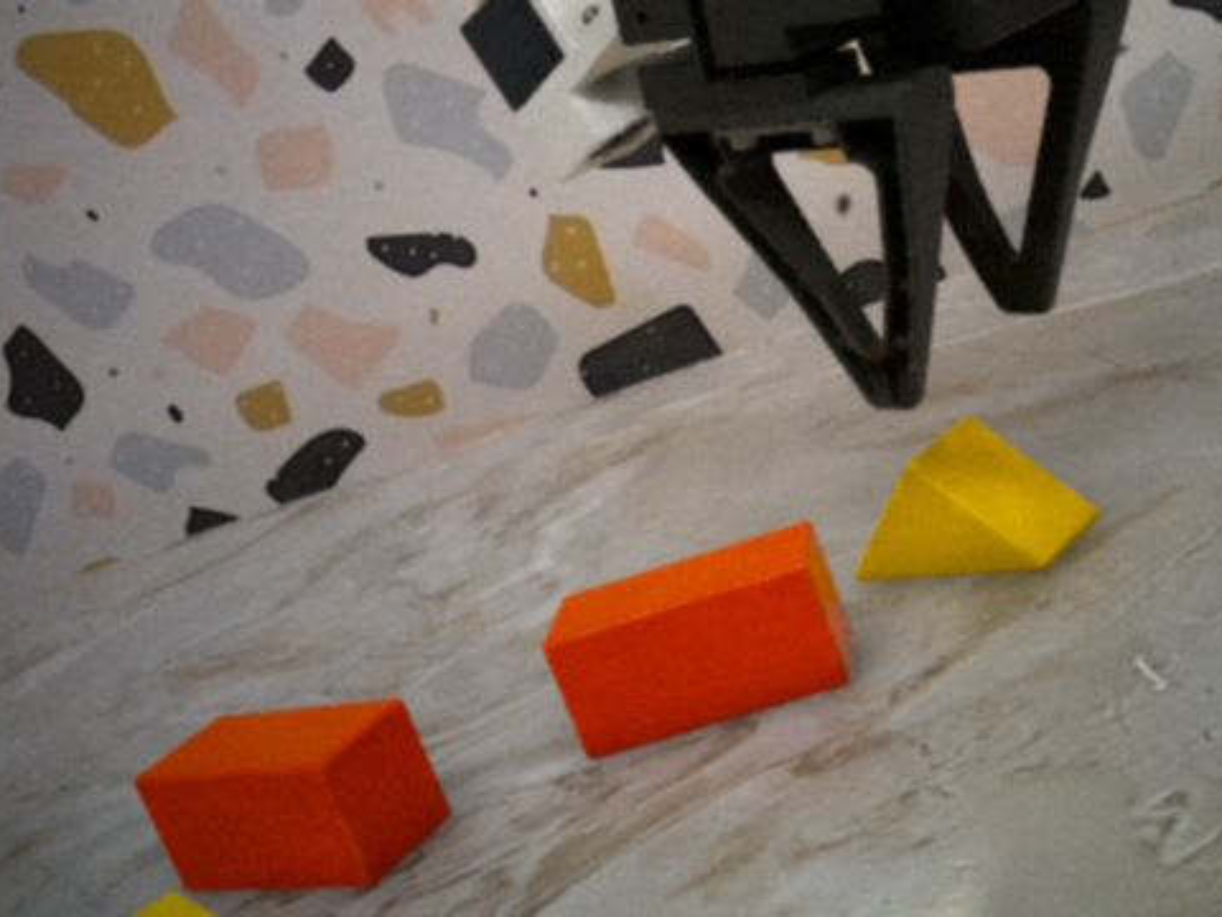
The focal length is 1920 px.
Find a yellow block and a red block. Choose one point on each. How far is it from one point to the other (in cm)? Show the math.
Yellow block: at (953, 500), depth ≈ 42.8 cm
Red block: at (737, 612), depth ≈ 39.6 cm
Difference in the image plane ≈ 5.2 cm
Depth difference = 42.8 - 39.6 = 3.2 cm
Total distance = √(difference in the image plane² + depth difference²) = √(5.2² + 3.2²) = 6.1 cm
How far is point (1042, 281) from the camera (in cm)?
44.0
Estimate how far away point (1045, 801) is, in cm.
32.5
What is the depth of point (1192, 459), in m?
0.46
